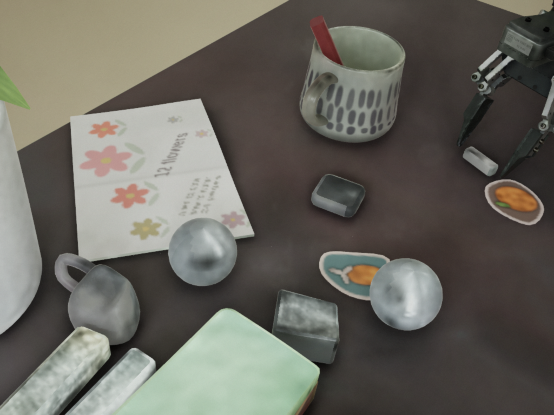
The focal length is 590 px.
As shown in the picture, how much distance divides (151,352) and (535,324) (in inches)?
12.35

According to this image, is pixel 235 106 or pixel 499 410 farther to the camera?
pixel 235 106

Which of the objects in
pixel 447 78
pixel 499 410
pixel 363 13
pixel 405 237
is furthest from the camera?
pixel 363 13

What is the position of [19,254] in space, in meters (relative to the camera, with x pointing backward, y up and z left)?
(-0.417, -0.033, 0.182)

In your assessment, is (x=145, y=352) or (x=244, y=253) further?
(x=244, y=253)

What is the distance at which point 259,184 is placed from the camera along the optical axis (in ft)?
1.93

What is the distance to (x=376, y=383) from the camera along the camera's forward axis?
0.44 metres

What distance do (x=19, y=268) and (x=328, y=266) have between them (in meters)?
0.25

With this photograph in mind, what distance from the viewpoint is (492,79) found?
610mm

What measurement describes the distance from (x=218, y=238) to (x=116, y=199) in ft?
0.46

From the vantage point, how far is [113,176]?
22.37 inches

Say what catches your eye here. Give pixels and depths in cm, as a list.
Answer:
- eraser [479, 161]: 63.0 cm
- white printed brochure [127, 211]: 53.7 cm
- long rectangular bar [81, 354]: 40.7 cm
- small grey container [99, 303]: 42.9 cm

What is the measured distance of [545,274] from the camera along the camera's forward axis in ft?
1.75

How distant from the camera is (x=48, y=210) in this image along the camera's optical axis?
0.54m

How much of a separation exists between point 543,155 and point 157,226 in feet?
1.44

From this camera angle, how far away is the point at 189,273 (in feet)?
1.50

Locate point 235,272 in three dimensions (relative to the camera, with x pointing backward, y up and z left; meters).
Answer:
(-0.503, -0.056, 0.035)

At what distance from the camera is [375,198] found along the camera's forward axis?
588mm
